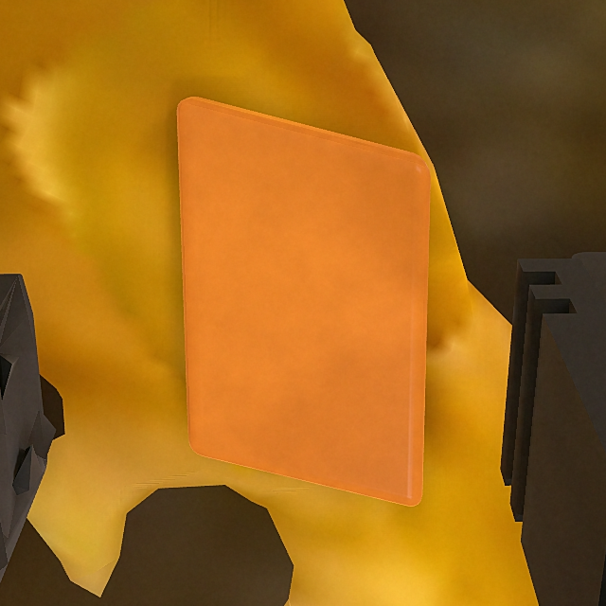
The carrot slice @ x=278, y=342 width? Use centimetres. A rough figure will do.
roughly 2cm

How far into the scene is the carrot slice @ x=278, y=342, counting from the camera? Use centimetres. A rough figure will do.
roughly 8cm

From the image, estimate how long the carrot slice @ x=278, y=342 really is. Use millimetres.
roughly 28mm

